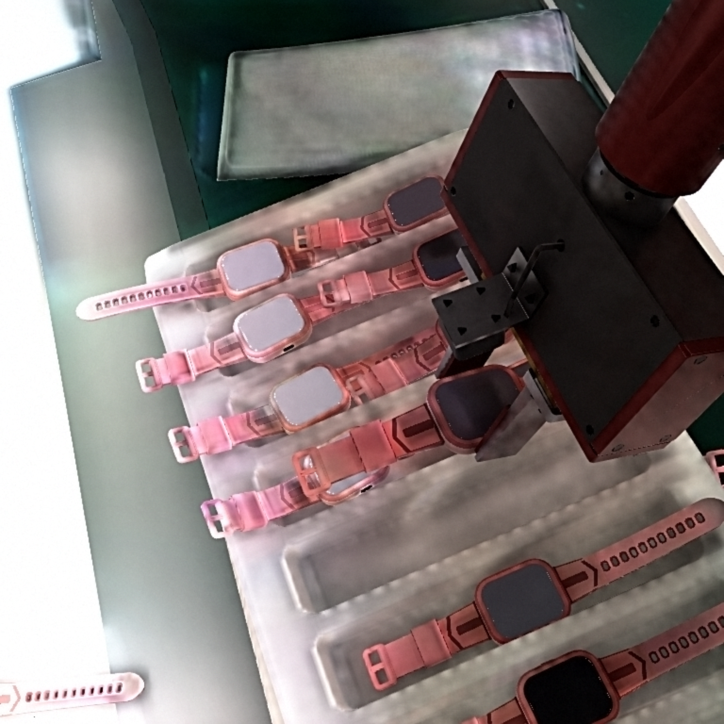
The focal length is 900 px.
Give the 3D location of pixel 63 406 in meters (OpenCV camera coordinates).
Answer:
(-0.242, 0.036, 0.732)

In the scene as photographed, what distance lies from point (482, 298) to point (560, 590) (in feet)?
0.766

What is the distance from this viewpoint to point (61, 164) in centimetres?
87.0

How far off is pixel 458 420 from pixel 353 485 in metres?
0.143

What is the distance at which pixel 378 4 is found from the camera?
89.7cm

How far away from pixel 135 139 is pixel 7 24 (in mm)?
246

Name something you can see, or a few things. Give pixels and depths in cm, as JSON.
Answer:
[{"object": "pink watch", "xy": [494, 388], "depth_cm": 48.0}]

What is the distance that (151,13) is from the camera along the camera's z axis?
944mm

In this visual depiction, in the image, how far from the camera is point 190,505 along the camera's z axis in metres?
0.673

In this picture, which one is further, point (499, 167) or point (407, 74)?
point (407, 74)

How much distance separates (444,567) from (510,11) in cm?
56.1

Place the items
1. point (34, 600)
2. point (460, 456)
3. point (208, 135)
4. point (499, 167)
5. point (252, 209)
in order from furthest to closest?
point (208, 135), point (252, 209), point (34, 600), point (460, 456), point (499, 167)

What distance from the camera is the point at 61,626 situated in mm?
638

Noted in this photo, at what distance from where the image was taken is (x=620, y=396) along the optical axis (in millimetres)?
349

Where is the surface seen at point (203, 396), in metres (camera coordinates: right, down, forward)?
(-0.113, 0.024, 0.643)

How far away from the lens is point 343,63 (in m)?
0.840

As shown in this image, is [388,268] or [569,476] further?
[388,268]

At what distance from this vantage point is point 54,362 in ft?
2.477
